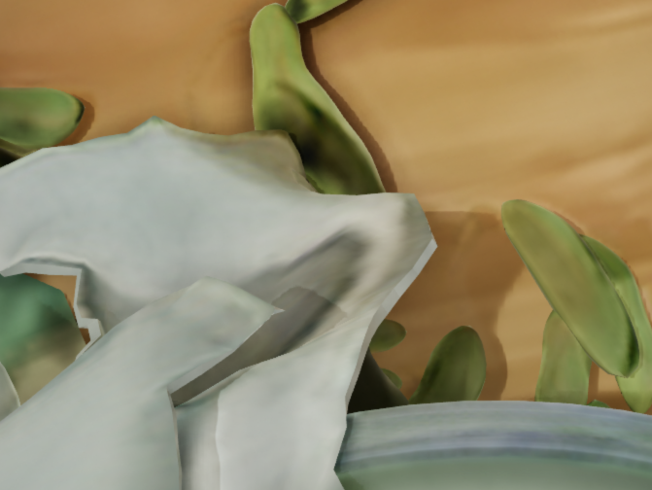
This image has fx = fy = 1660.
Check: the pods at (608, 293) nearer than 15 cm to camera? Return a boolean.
false
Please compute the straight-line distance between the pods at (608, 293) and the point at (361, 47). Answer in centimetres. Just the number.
7.3
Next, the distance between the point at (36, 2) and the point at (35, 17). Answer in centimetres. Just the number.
0.3
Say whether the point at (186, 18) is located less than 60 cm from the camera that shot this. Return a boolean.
true
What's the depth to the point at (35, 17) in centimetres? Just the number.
34.6
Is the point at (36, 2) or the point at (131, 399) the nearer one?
point at (131, 399)
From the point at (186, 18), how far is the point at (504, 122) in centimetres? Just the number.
7.0
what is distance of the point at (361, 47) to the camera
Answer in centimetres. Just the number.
34.7
